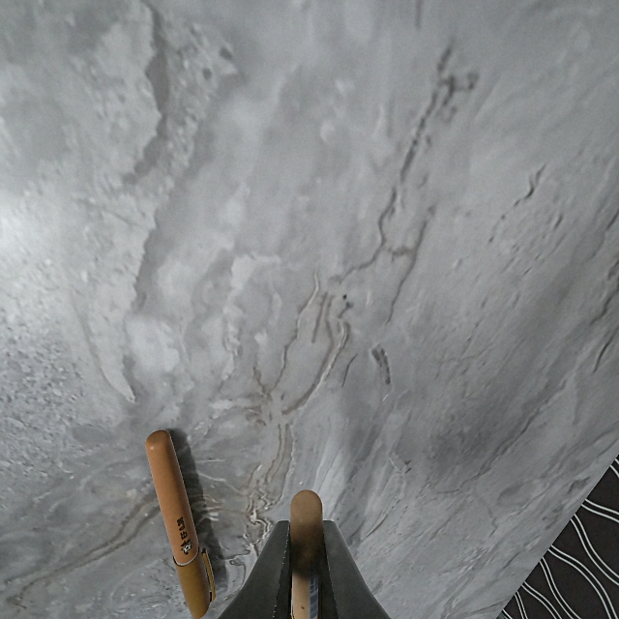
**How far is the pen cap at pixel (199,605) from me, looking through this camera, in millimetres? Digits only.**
156

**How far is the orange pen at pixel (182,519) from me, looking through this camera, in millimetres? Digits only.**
128

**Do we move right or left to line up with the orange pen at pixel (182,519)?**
left

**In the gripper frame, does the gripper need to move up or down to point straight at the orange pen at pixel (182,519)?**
down

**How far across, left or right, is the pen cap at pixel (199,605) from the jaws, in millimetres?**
left by 60

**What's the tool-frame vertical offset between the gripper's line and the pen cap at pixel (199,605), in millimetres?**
down by 91

